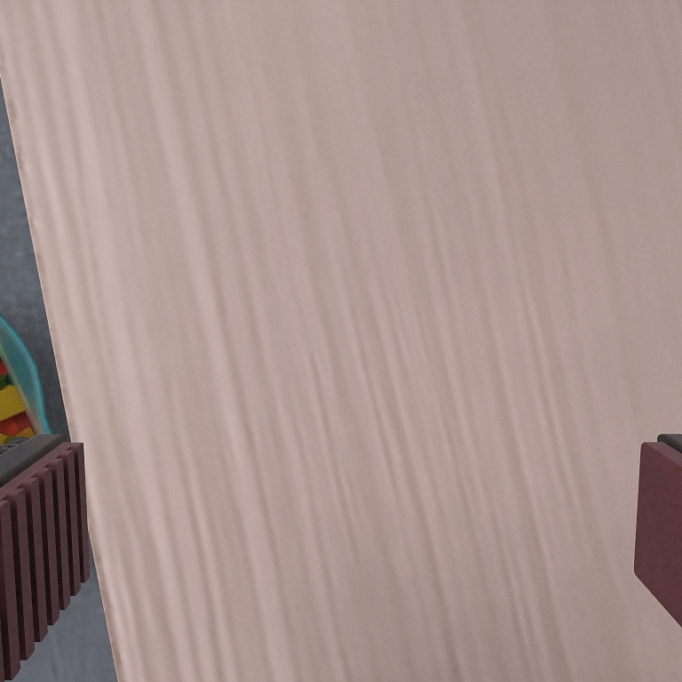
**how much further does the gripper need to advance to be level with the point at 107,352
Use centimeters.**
14.0

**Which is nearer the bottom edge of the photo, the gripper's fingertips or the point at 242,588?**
the point at 242,588

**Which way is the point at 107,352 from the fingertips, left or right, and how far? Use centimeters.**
8.7 to the left

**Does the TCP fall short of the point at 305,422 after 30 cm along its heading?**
no

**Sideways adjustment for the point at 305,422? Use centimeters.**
1.7 to the left

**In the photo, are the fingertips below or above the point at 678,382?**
below

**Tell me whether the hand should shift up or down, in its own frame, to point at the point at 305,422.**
down

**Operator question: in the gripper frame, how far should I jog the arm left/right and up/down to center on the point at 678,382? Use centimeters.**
16.1 to the right / 2.8 down

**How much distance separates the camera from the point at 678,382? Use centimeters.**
35.4

